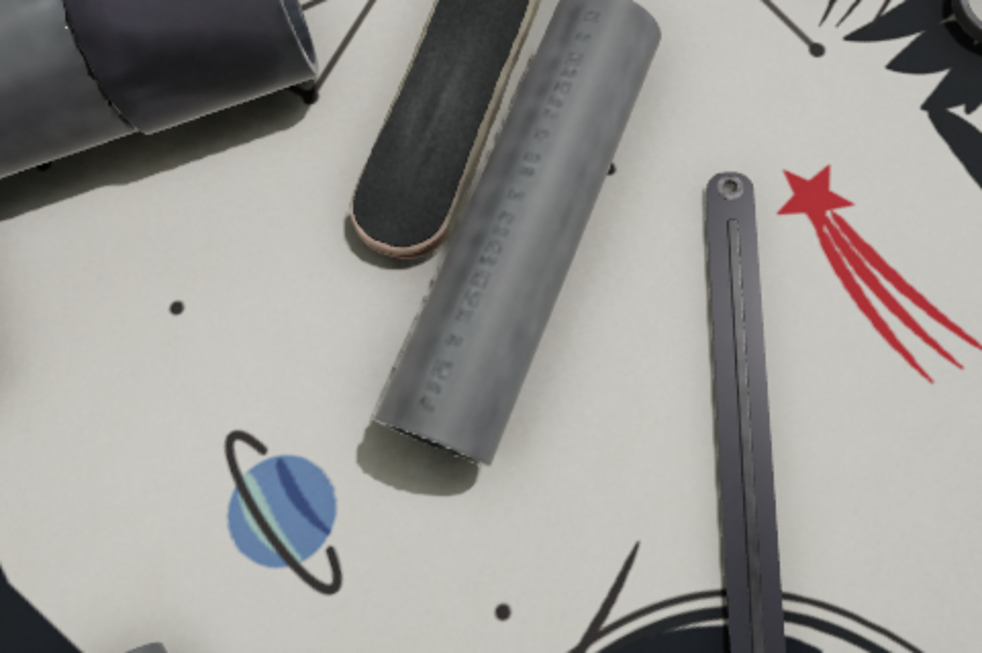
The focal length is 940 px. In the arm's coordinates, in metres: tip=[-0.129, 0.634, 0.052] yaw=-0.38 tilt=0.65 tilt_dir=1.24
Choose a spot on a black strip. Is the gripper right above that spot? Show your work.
Black strip: pixel (733, 345)
Going straight down, the gripper lands at: (572, 636)
Offset right in the picture ≈ 0.032 m
Offset up in the picture ≈ 0.049 m
Picture right, in the arm's axes = (cos(yaw), sin(yaw)) = (cos(-0.38), sin(-0.38)) = (0.929, -0.371)
Picture up, in the arm's axes = (-sin(yaw), cos(yaw)) = (0.371, 0.929)
Move = offset right · picture right + offset up · picture up = 0.032 · (0.929, -0.371) + 0.049 · (0.371, 0.929) = (0.048, 0.034) m
Goal = tip + move = (-0.129, 0.634) + (0.048, 0.034) = (-0.081, 0.668) m
Length of the move = √(0.048² + 0.034²) = 0.059 m
Lined up (within 0.02 m)? 0.059 ≥ 0.02, so no
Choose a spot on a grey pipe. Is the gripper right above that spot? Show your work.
Grey pipe: pixel (513, 225)
Going straight down, the gripper lands at: (572, 636)
Offset right in the picture ≈ -0.008 m
Offset up in the picture ≈ 0.068 m
Picture right, in the arm's axes = (cos(yaw), sin(yaw)) = (cos(-0.38), sin(-0.38)) = (0.929, -0.371)
Picture up, in the arm's axes = (-sin(yaw), cos(yaw)) = (0.371, 0.929)
Move = offset right · picture right + offset up · picture up = -0.008 · (0.929, -0.371) + 0.068 · (0.371, 0.929) = (0.018, 0.066) m
Goal = tip + move = (-0.129, 0.634) + (0.018, 0.066) = (-0.111, 0.700) m
Length of the move = √(0.018² + 0.066²) = 0.068 m
Lined up (within 0.02 m)? 0.068 ≥ 0.02, so no
